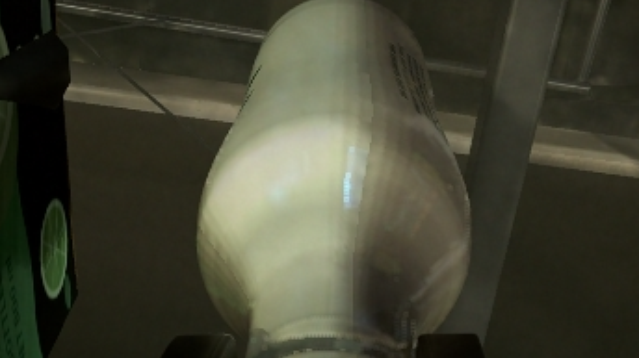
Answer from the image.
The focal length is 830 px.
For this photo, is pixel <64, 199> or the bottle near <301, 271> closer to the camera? The bottle near <301, 271> sits closer.
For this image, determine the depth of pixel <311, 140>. It's about 0.130 m away.
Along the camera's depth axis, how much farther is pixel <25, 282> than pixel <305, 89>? Around 0.067 m deeper.
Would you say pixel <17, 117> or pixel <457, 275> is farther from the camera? It would be pixel <17, 117>.
